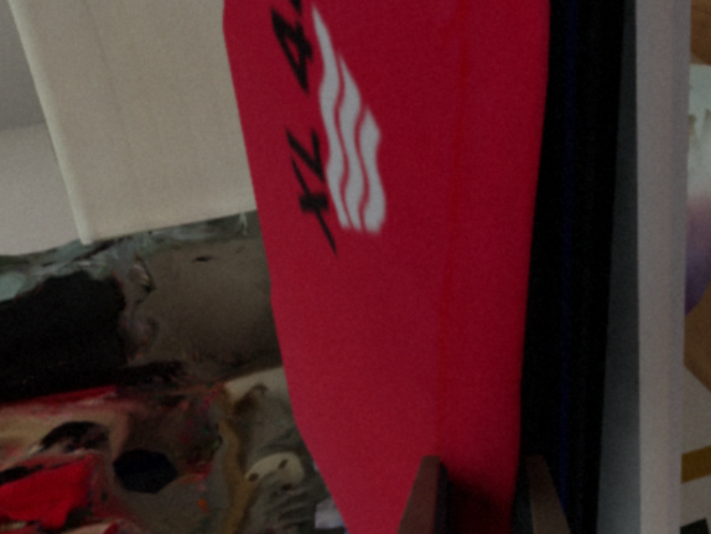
Prompt: How far off is pixel x=178, y=38 from whoever took this picture? In inches, please. Digits only.
Response: 49.8

Prompt: Give the depth of pixel x=518, y=522 relative to the camera. In inches, please. Digits only.
Response: 6.4

Prompt: Could you estimate how far pixel x=356, y=530 is from the camera? In inches, please. Digits only.
Response: 13.2

